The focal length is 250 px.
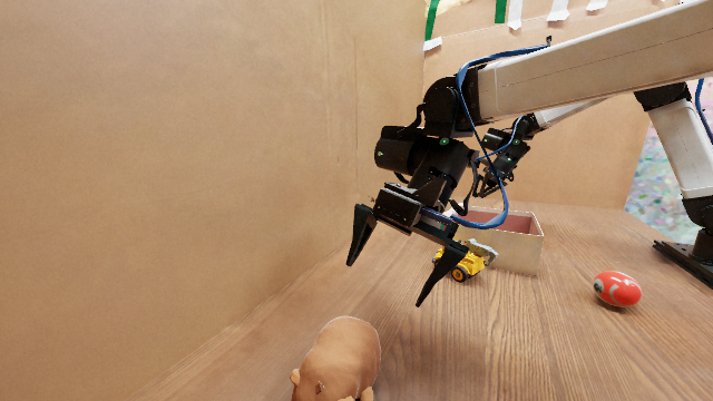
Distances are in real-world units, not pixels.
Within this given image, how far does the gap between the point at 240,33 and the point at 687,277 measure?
0.960 m

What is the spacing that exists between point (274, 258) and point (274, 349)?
162 millimetres

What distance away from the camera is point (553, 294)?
1.518 ft

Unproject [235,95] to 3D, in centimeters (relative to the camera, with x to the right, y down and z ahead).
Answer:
(-18.3, -15.9, 37.1)

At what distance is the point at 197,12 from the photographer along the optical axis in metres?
0.316

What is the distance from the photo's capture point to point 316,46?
51.9 cm

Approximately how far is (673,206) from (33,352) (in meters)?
1.616

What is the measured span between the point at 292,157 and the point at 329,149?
128mm

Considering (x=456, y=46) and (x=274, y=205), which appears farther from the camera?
(x=456, y=46)

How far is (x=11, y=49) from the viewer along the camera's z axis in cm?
20.0

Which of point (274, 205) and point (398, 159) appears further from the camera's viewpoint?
point (274, 205)

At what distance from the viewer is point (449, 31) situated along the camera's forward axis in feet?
3.688

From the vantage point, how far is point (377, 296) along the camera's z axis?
0.467 m

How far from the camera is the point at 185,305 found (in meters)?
0.337

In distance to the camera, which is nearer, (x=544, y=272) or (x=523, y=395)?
(x=523, y=395)

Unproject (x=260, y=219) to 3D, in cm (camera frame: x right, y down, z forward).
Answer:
(-17.0, 3.4, 43.4)

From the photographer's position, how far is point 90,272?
25.3 cm

